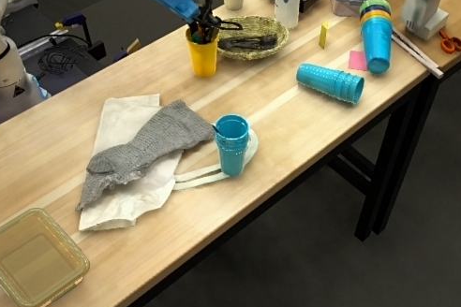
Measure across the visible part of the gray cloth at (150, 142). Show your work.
Actual size ≈ 32.4 cm
Opposite edges: (85, 180), (199, 115)
Apparent size = √((199 - 85)² + (180 - 115)²) = 131 px
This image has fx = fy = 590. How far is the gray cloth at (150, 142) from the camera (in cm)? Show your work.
Depth = focal length × actual size / apparent size = 590 × 32.4 / 131 = 145.9 cm
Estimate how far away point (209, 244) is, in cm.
138.7
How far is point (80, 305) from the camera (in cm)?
121.0
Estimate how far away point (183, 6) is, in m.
1.346
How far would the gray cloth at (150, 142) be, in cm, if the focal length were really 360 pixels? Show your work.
Depth = focal length × actual size / apparent size = 360 × 32.4 / 131 = 89.0 cm
